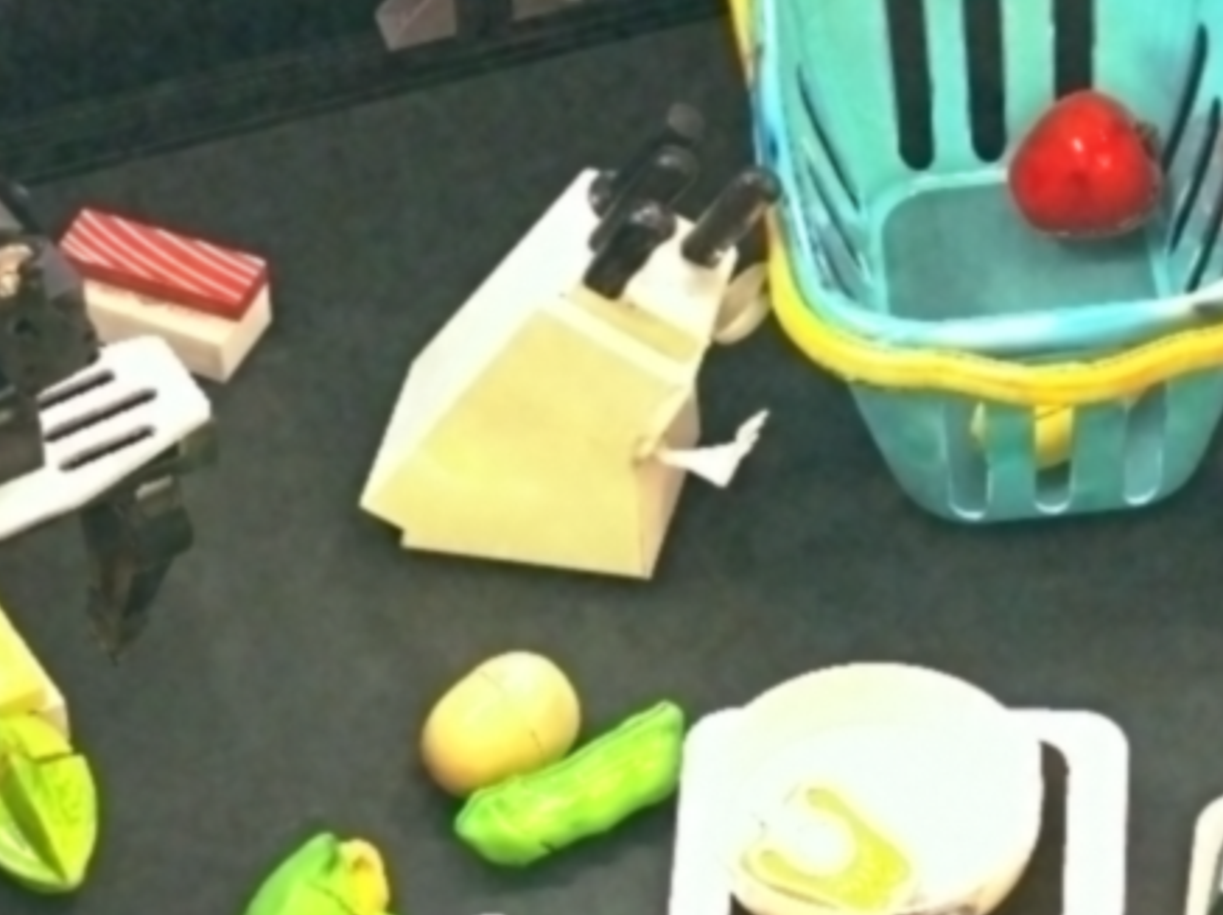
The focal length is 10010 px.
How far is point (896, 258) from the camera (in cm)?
369.7
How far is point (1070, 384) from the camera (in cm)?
347.0
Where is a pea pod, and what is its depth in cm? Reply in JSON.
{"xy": [535, 818], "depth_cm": 348.2}
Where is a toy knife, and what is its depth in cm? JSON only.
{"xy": [603, 300], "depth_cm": 350.5}
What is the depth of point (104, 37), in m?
3.761
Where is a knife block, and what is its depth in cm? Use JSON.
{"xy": [513, 370], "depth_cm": 353.2}
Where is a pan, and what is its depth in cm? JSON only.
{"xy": [916, 756], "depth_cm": 346.9}
